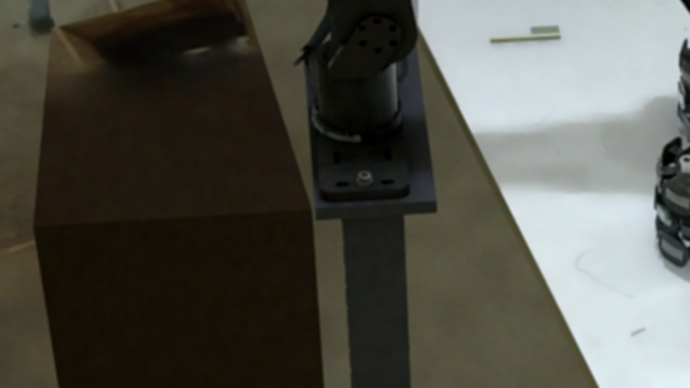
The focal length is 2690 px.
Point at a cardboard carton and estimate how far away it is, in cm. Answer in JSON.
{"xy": [197, 304], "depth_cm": 270.1}
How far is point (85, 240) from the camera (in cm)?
263.0
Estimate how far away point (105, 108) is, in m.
2.76
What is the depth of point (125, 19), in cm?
288.2
